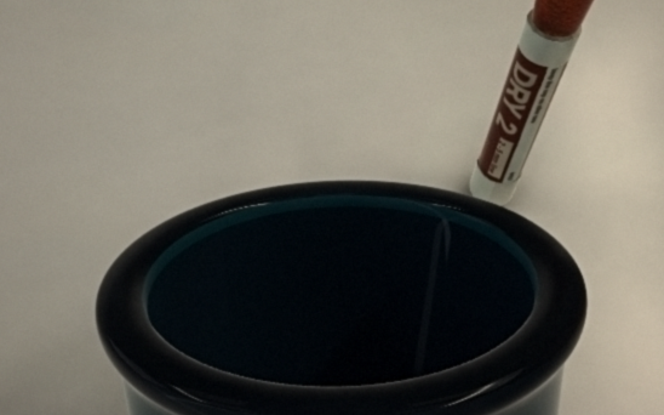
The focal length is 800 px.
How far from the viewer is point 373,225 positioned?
0.218 metres

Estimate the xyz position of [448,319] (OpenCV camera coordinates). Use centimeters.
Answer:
(3.2, 3.0, 21.7)

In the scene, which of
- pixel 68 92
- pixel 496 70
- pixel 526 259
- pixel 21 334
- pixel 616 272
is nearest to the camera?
pixel 526 259

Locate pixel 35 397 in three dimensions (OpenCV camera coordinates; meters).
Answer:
(-0.097, 0.062, 0.262)

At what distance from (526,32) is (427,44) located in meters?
0.125

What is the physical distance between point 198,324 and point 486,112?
0.189 meters

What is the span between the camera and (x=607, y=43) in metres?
0.379

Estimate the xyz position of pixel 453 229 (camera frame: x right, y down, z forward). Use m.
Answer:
(0.031, 0.006, 0.206)

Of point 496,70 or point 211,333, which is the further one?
point 496,70

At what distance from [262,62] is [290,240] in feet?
0.514

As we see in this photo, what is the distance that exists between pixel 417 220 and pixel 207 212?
0.180ft

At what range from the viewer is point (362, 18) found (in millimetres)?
376

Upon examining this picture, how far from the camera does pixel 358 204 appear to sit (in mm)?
216

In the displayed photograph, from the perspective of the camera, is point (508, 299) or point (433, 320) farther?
point (433, 320)

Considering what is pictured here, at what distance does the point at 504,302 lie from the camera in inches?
7.67

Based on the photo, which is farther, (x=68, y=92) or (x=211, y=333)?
(x=68, y=92)

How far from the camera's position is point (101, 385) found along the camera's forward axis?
0.266m

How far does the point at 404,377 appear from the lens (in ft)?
0.765

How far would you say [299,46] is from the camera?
1.190 ft

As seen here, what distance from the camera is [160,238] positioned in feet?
0.629

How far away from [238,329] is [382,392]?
3.60 inches

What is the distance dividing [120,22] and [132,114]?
0.056 meters

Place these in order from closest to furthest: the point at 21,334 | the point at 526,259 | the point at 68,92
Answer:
the point at 526,259 → the point at 21,334 → the point at 68,92
